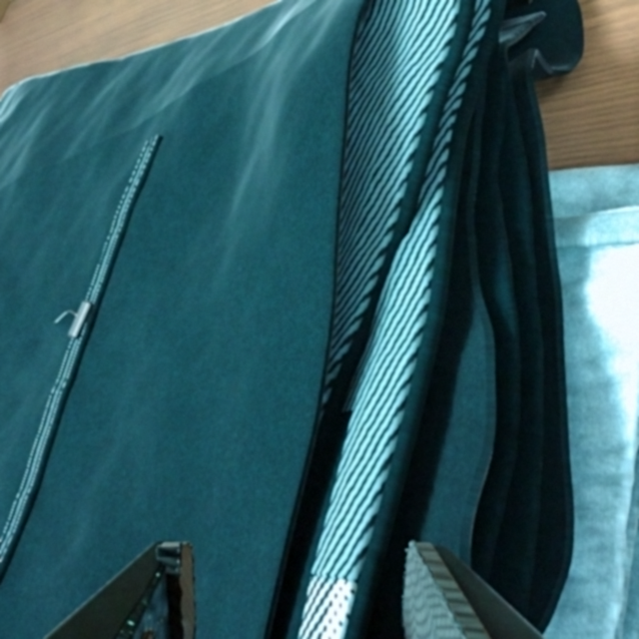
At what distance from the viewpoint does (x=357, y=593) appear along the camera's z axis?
0.115m

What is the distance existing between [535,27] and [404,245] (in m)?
0.125

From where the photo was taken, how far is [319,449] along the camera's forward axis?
0.136 m

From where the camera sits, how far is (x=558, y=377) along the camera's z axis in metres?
0.148

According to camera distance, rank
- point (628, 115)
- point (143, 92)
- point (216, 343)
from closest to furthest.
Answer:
point (216, 343)
point (628, 115)
point (143, 92)

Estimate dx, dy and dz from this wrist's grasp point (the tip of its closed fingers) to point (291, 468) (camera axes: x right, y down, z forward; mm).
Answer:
(-2, -8, 32)

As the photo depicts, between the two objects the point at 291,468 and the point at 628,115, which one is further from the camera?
the point at 628,115

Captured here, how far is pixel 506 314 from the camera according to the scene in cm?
14.0

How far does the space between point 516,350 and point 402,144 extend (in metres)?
0.047

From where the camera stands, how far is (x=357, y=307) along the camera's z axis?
0.144 meters

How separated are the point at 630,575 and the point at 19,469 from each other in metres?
0.149

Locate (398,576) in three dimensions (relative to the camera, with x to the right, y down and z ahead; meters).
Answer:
(0.013, 0.042, 0.122)

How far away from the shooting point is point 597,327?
0.495ft

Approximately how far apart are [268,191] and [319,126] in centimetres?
2.0

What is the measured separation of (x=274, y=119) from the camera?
0.541ft

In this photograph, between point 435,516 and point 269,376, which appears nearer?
point 435,516

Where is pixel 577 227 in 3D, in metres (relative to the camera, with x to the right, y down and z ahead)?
(0.057, -0.020, 0.164)

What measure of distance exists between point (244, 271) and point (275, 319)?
19mm

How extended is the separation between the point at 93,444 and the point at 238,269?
6.0 cm

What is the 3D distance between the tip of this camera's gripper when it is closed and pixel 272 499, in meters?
0.034

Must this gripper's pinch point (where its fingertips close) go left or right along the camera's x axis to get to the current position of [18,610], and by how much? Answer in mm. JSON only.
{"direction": "left", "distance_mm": 66}

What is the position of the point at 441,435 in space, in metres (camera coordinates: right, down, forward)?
(0.021, 0.020, 0.129)

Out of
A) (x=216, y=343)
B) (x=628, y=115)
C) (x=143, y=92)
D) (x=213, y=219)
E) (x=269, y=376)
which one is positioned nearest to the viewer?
(x=269, y=376)

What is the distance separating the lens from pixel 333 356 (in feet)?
0.467

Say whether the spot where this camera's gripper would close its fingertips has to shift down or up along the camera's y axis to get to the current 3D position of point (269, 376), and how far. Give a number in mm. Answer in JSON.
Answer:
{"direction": "up", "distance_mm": 23}

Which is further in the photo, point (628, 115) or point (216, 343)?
point (628, 115)

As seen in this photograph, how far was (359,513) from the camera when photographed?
0.121 m
